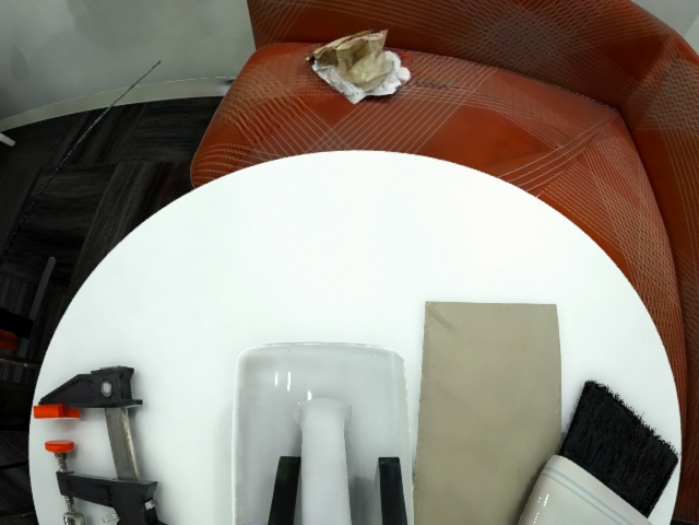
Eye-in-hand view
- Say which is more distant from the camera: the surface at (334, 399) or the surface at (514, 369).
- The surface at (514, 369).
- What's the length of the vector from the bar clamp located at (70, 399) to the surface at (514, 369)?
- 322 millimetres.
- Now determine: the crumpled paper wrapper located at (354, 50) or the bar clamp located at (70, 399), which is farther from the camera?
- The crumpled paper wrapper.
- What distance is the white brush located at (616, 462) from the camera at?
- 151 millimetres.
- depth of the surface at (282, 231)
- 235 millimetres.
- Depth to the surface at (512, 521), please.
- 155 millimetres.
